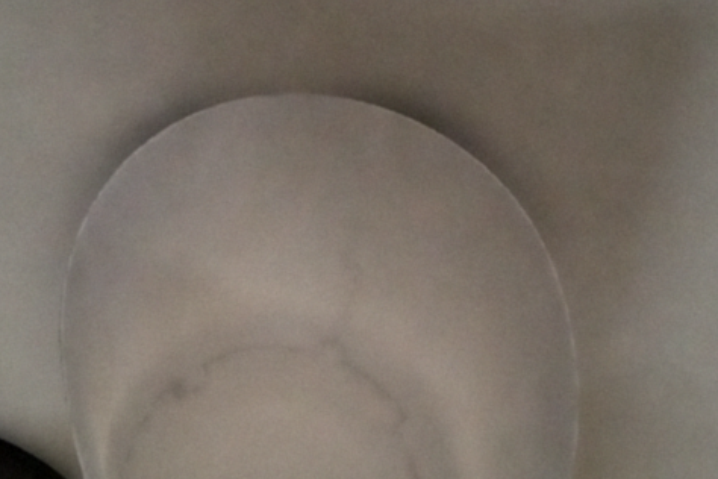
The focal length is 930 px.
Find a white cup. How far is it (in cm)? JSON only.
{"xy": [290, 320], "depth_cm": 15.2}
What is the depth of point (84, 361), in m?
0.103
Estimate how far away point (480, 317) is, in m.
0.122
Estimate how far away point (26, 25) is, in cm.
10.9
